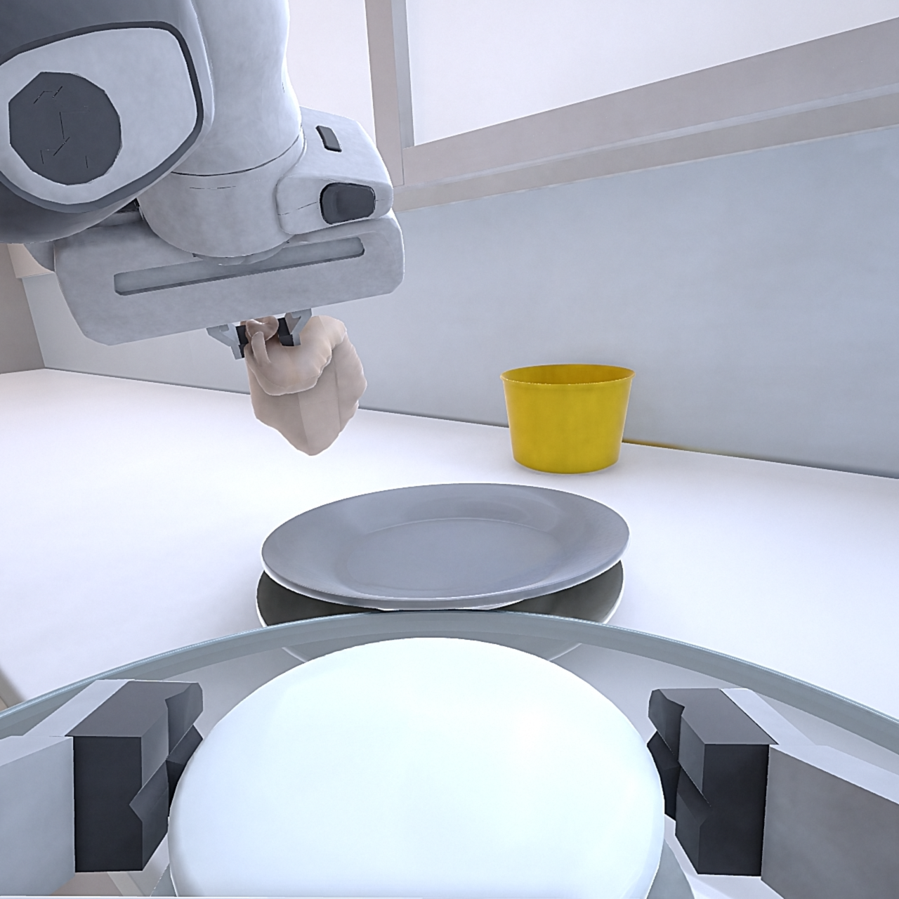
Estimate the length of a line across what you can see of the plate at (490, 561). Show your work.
Physical span ≈ 20.8 cm
Opposite edges: (262, 547), (629, 545)
Apparent span = √((629 − 262)² + (547 − 545)²) = 367 px
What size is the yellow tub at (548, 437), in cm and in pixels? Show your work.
Physical span ≈ 12.1 cm
Opposite edges: (507, 418), (625, 418)
Apparent span = 625 − 507 = 118 px
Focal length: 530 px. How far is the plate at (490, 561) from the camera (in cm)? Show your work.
Depth = focal length × physical span ÷ apparent span = 530 × 20.8 ÷ 367 = 30.0 cm
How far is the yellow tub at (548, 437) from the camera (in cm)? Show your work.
Depth = focal length × physical span ÷ apparent span = 530 × 12.1 ÷ 118 = 54.3 cm
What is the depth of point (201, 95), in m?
0.190
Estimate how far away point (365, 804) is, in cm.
6.2
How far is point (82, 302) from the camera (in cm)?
29.5
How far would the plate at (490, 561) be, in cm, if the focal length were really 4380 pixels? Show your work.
Depth = focal length × physical span ÷ apparent span = 4380 × 20.8 ÷ 367 = 248.2 cm
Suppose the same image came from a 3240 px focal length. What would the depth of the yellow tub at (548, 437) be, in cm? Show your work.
Depth = focal length × physical span ÷ apparent span = 3240 × 12.1 ÷ 118 = 332.2 cm
